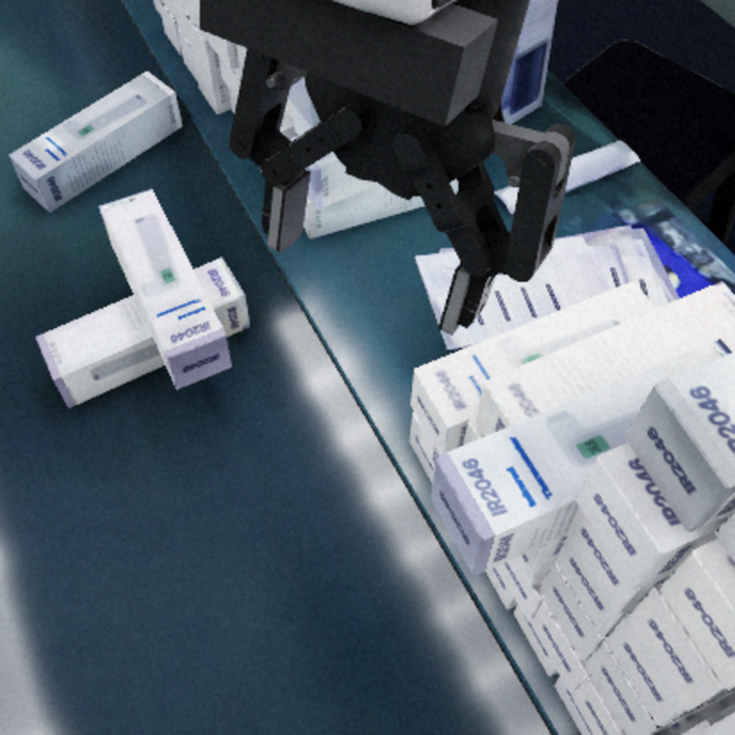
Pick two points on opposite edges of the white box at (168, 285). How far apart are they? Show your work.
True size ≈ 4.9 cm
Edge pixels: (137, 299), (194, 274)
Size in the image = √((194 − 137)² + (299 − 274)²) = 62 px
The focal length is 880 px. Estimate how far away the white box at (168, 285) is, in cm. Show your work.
Distance = focal length × true size / size in the image = 880 × 4.9 / 62 = 69.5 cm
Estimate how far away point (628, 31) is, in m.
2.13
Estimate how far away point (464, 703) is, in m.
0.60
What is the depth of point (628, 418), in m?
0.44
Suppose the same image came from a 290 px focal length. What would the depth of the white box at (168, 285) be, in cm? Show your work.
Distance = focal length × true size / size in the image = 290 × 4.9 / 62 = 22.9 cm
